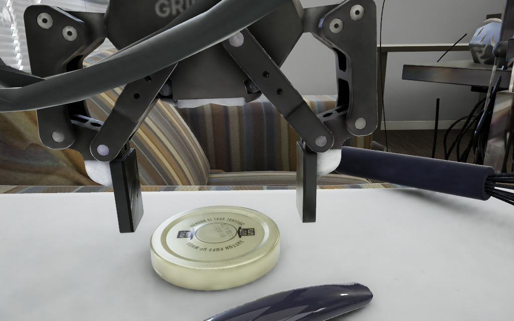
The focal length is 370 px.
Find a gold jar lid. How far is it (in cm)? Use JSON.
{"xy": [222, 241], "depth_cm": 18.4}
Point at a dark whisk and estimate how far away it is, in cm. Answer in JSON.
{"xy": [444, 178], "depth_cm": 23.9}
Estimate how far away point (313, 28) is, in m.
0.162
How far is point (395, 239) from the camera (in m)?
0.204
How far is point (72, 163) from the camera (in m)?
0.470
